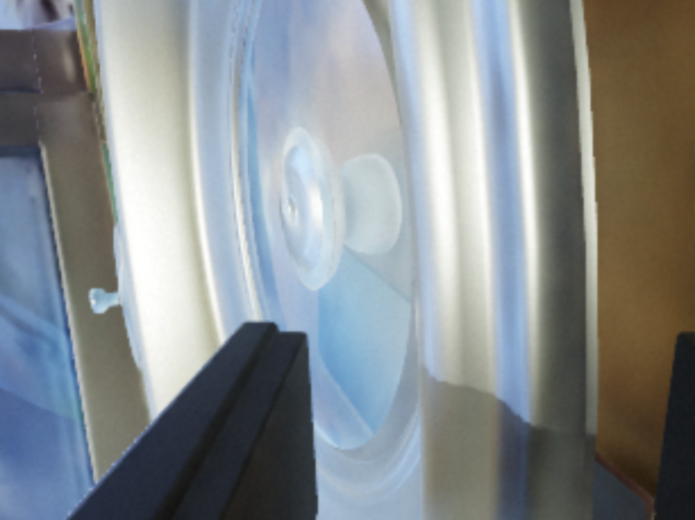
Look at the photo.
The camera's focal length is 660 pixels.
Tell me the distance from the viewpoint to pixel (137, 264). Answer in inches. About 13.5 inches from the camera.
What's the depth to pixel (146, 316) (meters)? I'd say 0.340 meters.
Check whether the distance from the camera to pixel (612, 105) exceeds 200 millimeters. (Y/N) N
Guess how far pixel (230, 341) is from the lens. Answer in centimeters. The depth is 6.5 centimeters.
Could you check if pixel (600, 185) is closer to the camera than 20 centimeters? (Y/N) Y
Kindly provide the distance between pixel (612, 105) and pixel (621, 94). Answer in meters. Approximately 0.003 meters.
